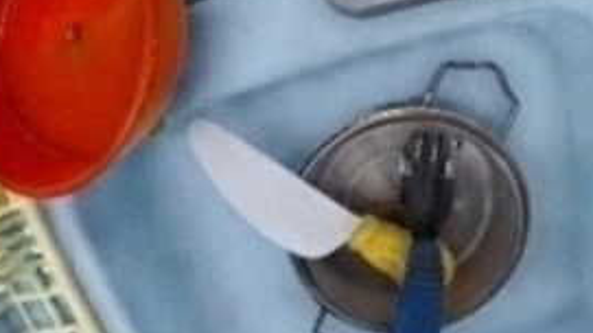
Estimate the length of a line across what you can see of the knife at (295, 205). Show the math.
Real size: about 2.6 cm
Edges: (275, 242), (308, 184)
Apparent size = sqrt((308 - 275)^2 + (242 - 184)^2) = 67 px
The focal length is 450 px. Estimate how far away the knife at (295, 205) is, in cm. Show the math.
Distance = focal length * real size / apparent size = 450 * 2.6 / 67 = 17.5 cm
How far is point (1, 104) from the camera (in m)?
0.124
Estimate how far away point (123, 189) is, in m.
0.176
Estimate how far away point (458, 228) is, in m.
0.207
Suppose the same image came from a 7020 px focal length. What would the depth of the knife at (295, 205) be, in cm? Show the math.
Distance = focal length * real size / apparent size = 7020 * 2.6 / 67 = 272.4 cm
